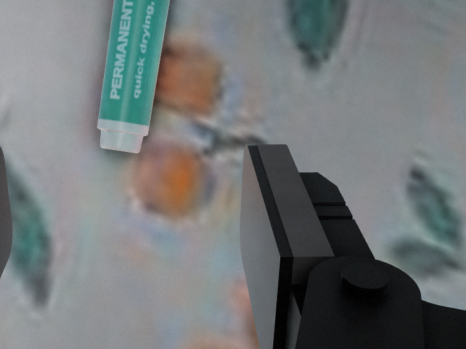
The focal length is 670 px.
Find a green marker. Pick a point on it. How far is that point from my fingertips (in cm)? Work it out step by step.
Where the fingertips would meet: pixel (123, 207), depth ≈ 11.4 cm
Green marker: pixel (132, 32), depth ≈ 18.2 cm
Forward = object depth - fingertip depth = 18.2 - 11.4 = 6.8 cm
Right of the fingertips ≈ -0.3 cm
Down from the fingertips ≈ -4.3 cm
Distance = sqrt(forward^2 + right^2 + down^2) = sqrt(6.8^2 + (-0.3)^2 + (-4.3)^2) = 8.1 cm
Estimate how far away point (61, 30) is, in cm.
19.6
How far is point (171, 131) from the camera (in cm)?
19.8
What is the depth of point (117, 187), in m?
0.197
